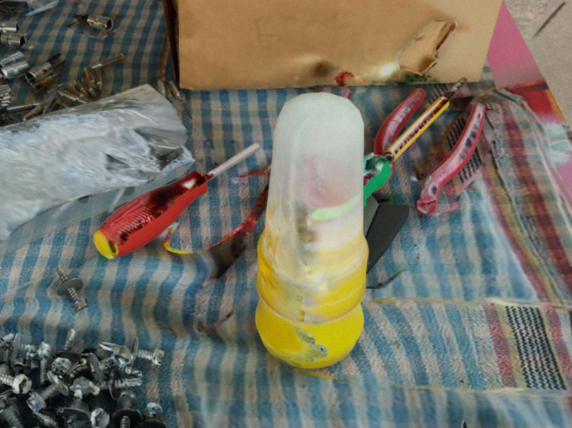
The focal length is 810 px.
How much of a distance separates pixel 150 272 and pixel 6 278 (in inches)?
3.00

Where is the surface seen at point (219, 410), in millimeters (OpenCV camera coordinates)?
(-30, 90, 374)

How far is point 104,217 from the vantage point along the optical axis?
1.537ft

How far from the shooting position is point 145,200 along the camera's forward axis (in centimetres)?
44.4

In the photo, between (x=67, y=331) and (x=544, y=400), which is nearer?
(x=544, y=400)

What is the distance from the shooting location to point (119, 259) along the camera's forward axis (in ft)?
1.440

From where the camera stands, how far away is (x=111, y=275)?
0.433m

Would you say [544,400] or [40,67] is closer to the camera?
[544,400]

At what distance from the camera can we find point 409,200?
48.4cm

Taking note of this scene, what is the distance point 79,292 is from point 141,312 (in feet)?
0.120

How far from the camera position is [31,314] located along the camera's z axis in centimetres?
40.8

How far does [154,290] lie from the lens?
16.81 inches

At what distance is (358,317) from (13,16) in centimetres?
40.6

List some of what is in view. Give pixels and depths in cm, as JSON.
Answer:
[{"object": "red handled pliers", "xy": [439, 178], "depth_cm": 48.1}, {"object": "screw", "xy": [38, 401], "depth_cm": 35.3}]

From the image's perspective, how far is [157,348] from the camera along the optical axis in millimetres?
399

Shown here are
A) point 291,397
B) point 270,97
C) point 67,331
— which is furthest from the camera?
point 270,97

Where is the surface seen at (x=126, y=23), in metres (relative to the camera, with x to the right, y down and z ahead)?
(-0.125, -0.150, 0.635)

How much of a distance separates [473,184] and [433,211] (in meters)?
0.039
